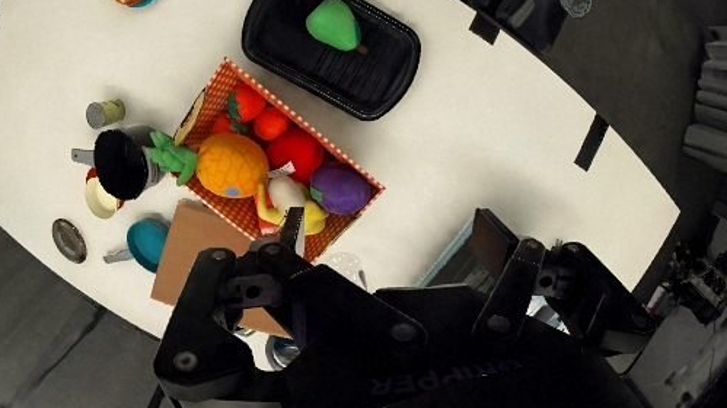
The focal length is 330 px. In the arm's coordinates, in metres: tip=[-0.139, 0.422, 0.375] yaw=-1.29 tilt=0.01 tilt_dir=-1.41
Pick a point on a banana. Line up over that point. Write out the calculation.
Banana: at (295, 195)
Going straight down, the gripper lands at: (350, 115)
Error right in the picture ≈ -0.075 m
Error up in the picture ≈ -0.089 m
Picture right, in the arm's axes = (cos(yaw), sin(yaw)) = (cos(-1.29), sin(-1.29)) = (0.277, -0.961)
Picture up, in the arm's axes = (-sin(yaw), cos(yaw)) = (0.961, 0.277)
Move = error right · picture right + error up · picture up = -0.075 · (0.277, -0.961) + (-0.089) · (0.961, 0.277) = (-0.106, 0.047) m
New position = tip + move = (-0.139, 0.422) + (-0.106, 0.047) = (-0.245, 0.469) m
Length of the move = √((-0.106)² + 0.047²) = 0.116 m
Lined up already (within 0.02 m)? 0.116 ≥ 0.02, so no
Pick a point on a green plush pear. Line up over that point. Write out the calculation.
Green plush pear: at (338, 34)
Going straight down, the gripper lands at: (350, 115)
Error right in the picture ≈ -0.024 m
Error up in the picture ≈ 0.118 m
Picture right, in the arm's axes = (cos(yaw), sin(yaw)) = (cos(-1.29), sin(-1.29)) = (0.277, -0.961)
Picture up, in the arm's axes = (-sin(yaw), cos(yaw)) = (0.961, 0.277)
Move = error right · picture right + error up · picture up = -0.024 · (0.277, -0.961) + 0.118 · (0.961, 0.277) = (0.107, 0.056) m
New position = tip + move = (-0.139, 0.422) + (0.107, 0.056) = (-0.032, 0.478) m
Length of the move = √(0.107² + 0.056²) = 0.121 m
Lined up already (within 0.02 m)? 0.121 ≥ 0.02, so no
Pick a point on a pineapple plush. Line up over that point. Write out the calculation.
Pineapple plush: at (230, 163)
Going straight down, the gripper lands at: (350, 115)
Error right in the picture ≈ -0.152 m
Error up in the picture ≈ -0.044 m
Picture right, in the arm's axes = (cos(yaw), sin(yaw)) = (cos(-1.29), sin(-1.29)) = (0.277, -0.961)
Picture up, in the arm's axes = (-sin(yaw), cos(yaw)) = (0.961, 0.277)
Move = error right · picture right + error up · picture up = -0.152 · (0.277, -0.961) + (-0.044) · (0.961, 0.277) = (-0.084, 0.134) m
New position = tip + move = (-0.139, 0.422) + (-0.084, 0.134) = (-0.223, 0.556) m
Length of the move = √((-0.084)² + 0.134²) = 0.158 m
Lined up already (within 0.02 m)? 0.158 ≥ 0.02, so no
